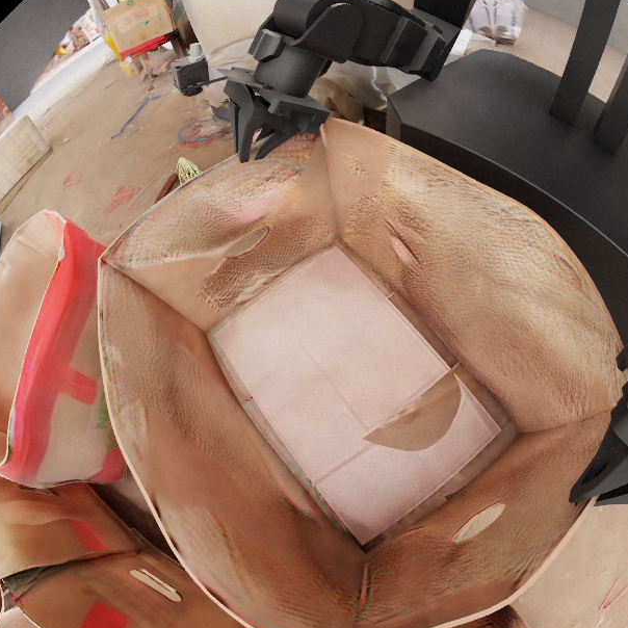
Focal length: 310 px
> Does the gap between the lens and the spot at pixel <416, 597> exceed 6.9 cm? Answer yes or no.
Yes
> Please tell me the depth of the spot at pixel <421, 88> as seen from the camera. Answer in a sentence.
I'd estimate 41.7 cm.
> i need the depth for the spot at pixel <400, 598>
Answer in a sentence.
I'd estimate 17.9 cm.
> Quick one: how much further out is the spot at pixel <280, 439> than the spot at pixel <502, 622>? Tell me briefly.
Roughly 27.1 cm farther from the camera.
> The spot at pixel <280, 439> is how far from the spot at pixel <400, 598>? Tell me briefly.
Approximately 27.3 cm.
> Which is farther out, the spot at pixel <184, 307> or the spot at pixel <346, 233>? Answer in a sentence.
That would be the spot at pixel <346, 233>.
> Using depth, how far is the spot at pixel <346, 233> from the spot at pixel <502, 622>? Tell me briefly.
roughly 55.3 cm
